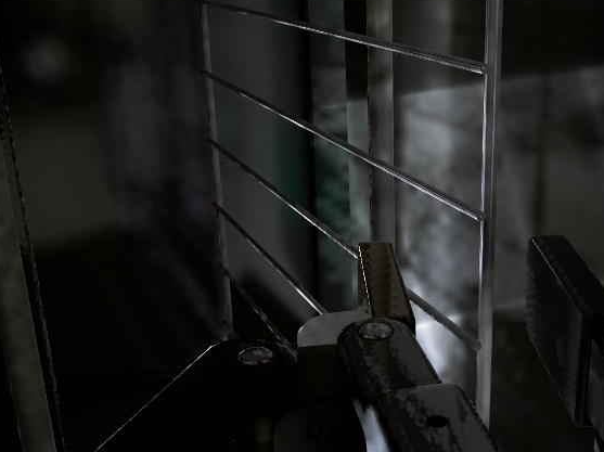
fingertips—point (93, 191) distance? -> About 19.6 centimetres straight-line.
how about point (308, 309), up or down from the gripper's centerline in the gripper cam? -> Move down in the image.
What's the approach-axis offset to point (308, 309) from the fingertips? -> 18.9 centimetres along the approach axis.
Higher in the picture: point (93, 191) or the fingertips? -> In the picture, point (93, 191) appears higher than the fingertips.
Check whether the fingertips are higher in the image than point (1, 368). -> Yes.
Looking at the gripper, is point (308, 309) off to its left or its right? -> Looks like left.
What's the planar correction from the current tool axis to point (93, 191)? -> You'd move 11.7 centimetres to the left and 3.3 centimetres down.
